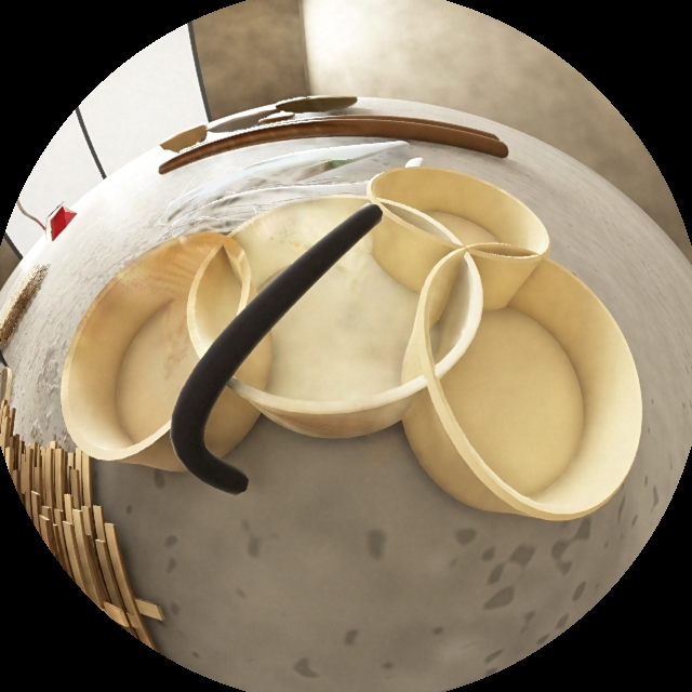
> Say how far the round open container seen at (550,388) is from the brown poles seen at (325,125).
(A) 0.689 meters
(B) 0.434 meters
A
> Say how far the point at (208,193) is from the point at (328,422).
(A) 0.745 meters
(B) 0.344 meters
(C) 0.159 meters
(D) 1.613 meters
B
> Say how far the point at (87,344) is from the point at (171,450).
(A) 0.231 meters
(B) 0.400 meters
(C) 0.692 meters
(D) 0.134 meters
D
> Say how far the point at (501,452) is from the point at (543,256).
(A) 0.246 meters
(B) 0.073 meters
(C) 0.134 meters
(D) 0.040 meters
C
